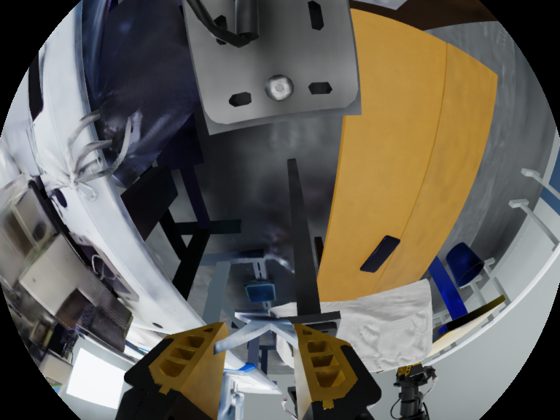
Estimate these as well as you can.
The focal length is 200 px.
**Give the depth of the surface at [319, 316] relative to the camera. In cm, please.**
22.7 centimetres.

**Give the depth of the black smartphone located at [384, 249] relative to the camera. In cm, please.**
59.5 centimetres.

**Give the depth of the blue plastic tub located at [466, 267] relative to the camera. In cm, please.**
110.0 centimetres.

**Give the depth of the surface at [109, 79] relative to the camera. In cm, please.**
13.6 centimetres.

